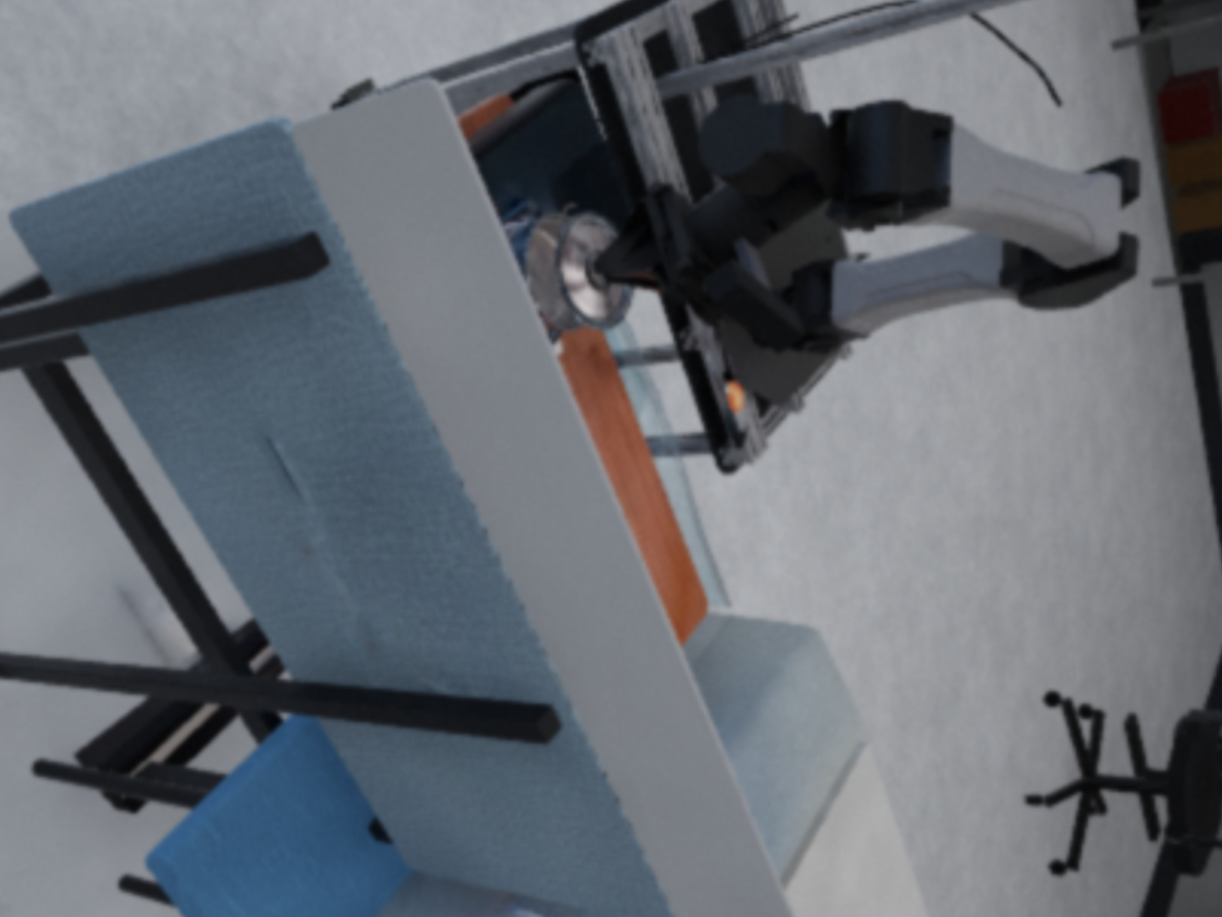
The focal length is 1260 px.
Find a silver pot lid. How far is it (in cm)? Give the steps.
Location: (607, 309)
Endpoints: (576, 213), (606, 328)
Apparent size = sqrt((606 - 576)^2 + (328 - 213)^2) = 119 px
Actual size: about 9.7 cm
Distance from the camera = focal length * actual size / apparent size = 1260 * 9.7 / 119 = 102.7 cm
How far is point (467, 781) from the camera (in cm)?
104.8
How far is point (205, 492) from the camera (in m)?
0.986
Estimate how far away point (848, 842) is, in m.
1.605
